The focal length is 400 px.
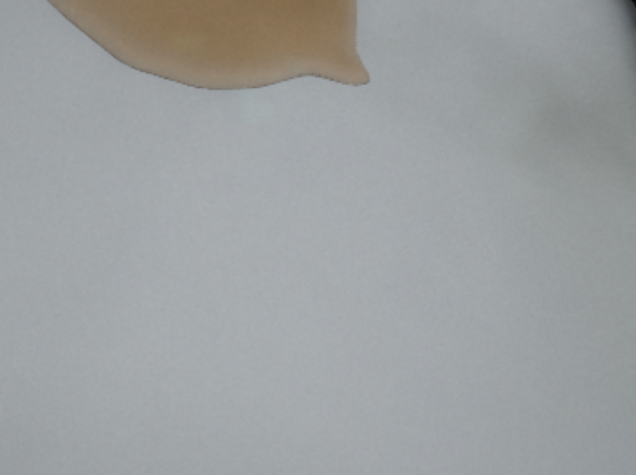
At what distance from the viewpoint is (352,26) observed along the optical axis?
0.082m

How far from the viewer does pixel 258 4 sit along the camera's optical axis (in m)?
0.077

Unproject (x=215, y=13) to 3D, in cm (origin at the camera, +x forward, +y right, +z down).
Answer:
(7.3, -2.0, -4.3)

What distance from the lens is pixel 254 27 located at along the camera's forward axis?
0.074m

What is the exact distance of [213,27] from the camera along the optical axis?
0.072 m

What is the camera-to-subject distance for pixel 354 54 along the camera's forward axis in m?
0.079

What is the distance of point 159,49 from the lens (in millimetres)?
67

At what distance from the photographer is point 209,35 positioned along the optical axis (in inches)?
2.79

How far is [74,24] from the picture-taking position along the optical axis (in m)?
0.066

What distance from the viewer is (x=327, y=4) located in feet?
0.271
